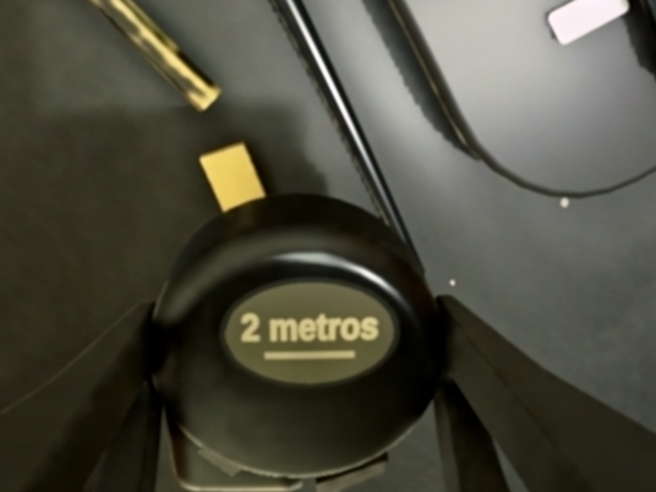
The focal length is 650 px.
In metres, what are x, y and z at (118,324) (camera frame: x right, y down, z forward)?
(-0.033, 0.013, 0.099)

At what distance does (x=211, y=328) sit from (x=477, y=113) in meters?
0.08

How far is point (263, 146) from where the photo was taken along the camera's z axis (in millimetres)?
156

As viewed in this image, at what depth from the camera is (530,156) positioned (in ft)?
0.47

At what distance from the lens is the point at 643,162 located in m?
0.14

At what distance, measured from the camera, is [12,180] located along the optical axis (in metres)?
0.15

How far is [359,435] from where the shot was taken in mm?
108

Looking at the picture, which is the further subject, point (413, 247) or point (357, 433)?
point (413, 247)

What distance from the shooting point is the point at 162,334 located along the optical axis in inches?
3.91

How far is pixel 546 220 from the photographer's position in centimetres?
17.0

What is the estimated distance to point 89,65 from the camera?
5.68 inches

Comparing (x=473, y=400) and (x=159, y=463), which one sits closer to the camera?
(x=473, y=400)

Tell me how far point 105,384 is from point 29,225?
0.10 m

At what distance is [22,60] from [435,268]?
120 millimetres

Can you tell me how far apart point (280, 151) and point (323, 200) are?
53 millimetres

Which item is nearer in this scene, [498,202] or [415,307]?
[415,307]

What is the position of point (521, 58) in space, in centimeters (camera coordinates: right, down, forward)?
(4.2, -4.1, 13.3)

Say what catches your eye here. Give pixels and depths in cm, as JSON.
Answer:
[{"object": "black tape measure", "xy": [313, 377], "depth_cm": 10.3}]
